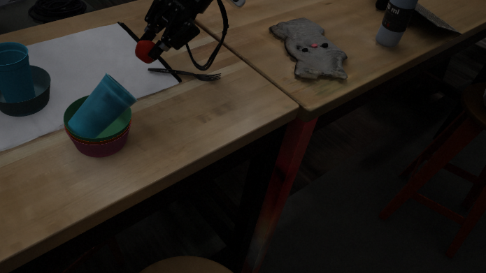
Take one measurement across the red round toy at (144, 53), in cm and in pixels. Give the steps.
Real span ≈ 4.1 cm
Endpoints: (144, 62), (145, 40)
Span in pixels = √((145 - 144)² + (62 - 40)²) = 22 px
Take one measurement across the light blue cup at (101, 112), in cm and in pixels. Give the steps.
Real span ≈ 6.0 cm
Endpoints: (86, 99), (112, 122)
Span in pixels = √((112 - 86)² + (122 - 99)²) = 35 px
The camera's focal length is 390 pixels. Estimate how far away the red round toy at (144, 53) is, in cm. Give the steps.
Depth = focal length × real span / span in pixels = 390 × 4.1 / 22 = 72.7 cm
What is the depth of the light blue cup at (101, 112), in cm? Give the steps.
Depth = focal length × real span / span in pixels = 390 × 6.0 / 35 = 66.9 cm
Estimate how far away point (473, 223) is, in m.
1.634
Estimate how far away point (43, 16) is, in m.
1.327
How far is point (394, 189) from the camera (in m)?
2.025
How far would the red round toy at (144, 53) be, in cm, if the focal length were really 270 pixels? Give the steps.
Depth = focal length × real span / span in pixels = 270 × 4.1 / 22 = 50.3 cm
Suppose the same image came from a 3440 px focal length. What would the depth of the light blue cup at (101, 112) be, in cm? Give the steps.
Depth = focal length × real span / span in pixels = 3440 × 6.0 / 35 = 589.7 cm
